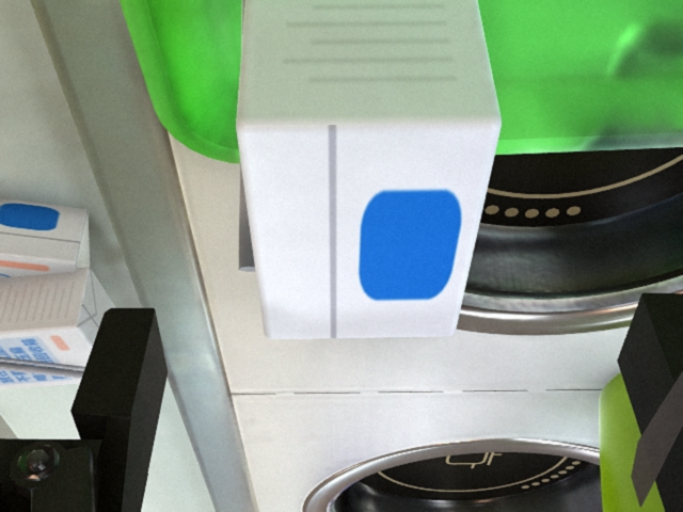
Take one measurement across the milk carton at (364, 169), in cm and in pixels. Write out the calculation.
Real span ≈ 4.0 cm
Opposite edges: (240, 169), (491, 169)
Span in pixels = 491 - 240 = 251 px
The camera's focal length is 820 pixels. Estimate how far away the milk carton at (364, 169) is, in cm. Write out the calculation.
Depth = focal length × real span / span in pixels = 820 × 4.0 / 251 = 13.1 cm
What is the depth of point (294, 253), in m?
0.145
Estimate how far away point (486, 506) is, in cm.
65.5
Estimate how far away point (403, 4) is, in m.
0.138
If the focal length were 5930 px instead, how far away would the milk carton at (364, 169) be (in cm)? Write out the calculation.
Depth = focal length × real span / span in pixels = 5930 × 4.0 / 251 = 94.5 cm
